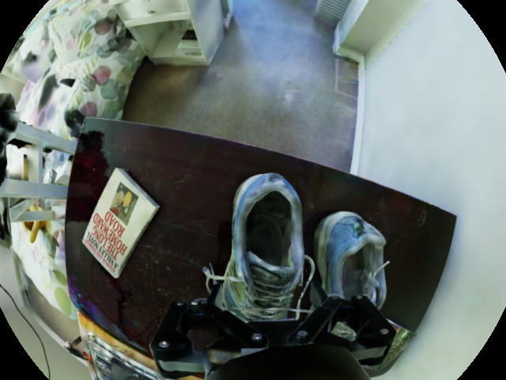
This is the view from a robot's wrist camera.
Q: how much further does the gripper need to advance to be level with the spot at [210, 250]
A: It's 9.9 centimetres.
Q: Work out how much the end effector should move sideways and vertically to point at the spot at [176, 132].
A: 13.7 centimetres left and 19.2 centimetres up, roughly.
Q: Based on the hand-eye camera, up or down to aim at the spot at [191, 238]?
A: Move up in the image.
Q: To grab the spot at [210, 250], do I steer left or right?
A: left
